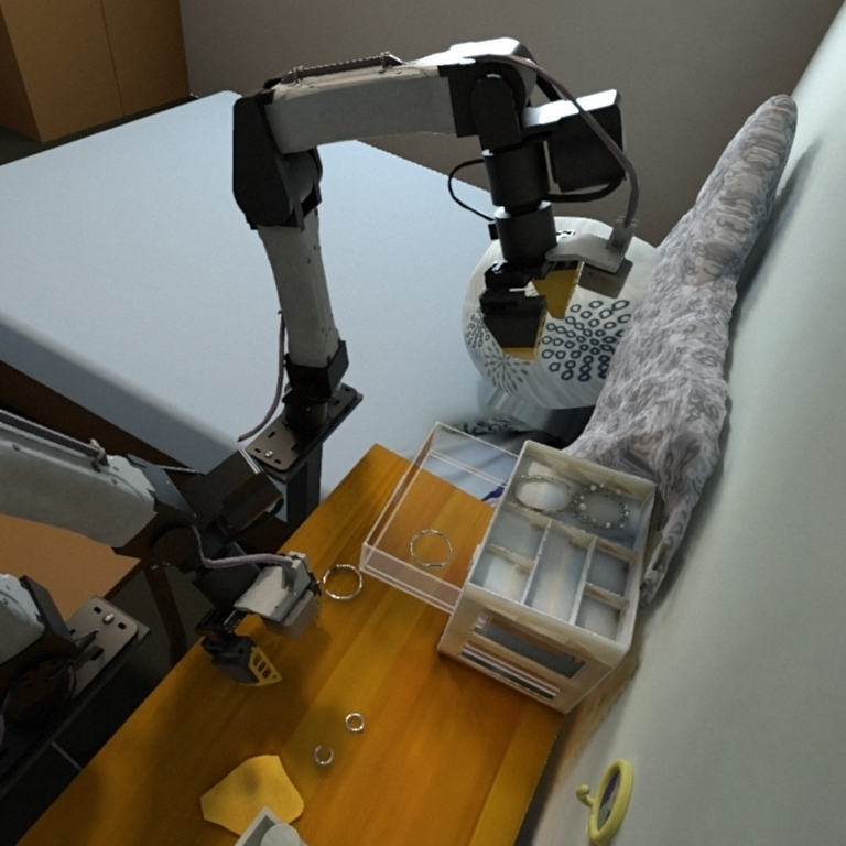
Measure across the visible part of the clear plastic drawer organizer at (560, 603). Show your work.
True size ≈ 30.4 cm
Edge pixels: (394, 490), (636, 611)
Size in pixels = √((636 − 394)² + (611 − 490)²) = 271 px
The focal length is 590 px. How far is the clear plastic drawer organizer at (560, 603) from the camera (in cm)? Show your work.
Depth = focal length × true size / size in pixels = 590 × 30.4 / 271 = 66.2 cm
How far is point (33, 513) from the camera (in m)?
0.412
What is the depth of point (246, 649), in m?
0.581
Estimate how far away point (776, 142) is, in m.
1.029
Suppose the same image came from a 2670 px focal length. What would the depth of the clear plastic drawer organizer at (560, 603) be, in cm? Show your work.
Depth = focal length × true size / size in pixels = 2670 × 30.4 / 271 = 299.5 cm
